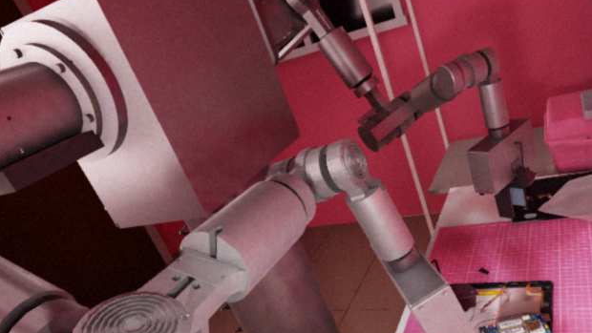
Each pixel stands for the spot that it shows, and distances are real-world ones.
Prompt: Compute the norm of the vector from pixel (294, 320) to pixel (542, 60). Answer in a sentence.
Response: I'd say 178.5 centimetres.

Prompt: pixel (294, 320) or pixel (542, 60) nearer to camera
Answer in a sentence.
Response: The closer one is pixel (294, 320).

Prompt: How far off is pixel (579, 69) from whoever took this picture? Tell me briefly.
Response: Roughly 194.1 centimetres.

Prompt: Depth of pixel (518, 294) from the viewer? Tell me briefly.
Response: 69.4 centimetres, roughly.

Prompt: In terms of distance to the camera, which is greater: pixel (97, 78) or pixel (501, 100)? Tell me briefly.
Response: Pixel (501, 100), by depth.

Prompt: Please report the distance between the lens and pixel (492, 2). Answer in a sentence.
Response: The depth is 199.9 centimetres.

